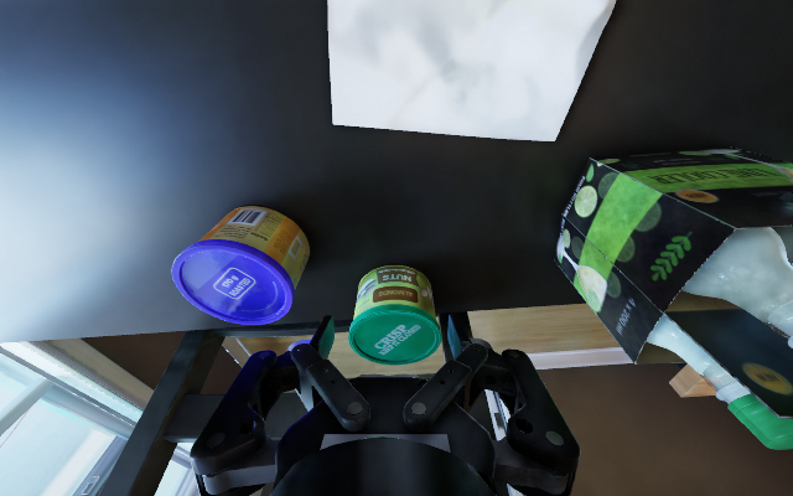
Using the camera on the wrist, should the hand be nudged up or down to point right at the can at (269,236)?
Nudge it up.
Please report the left/right offset of the green can at (415,288) from the gripper.
Maybe 2.2cm to the right.
Which way should you move, and how far in each direction, so you point directly at point (184,168)?
Approximately 16.9cm to the left and 11.6cm up.
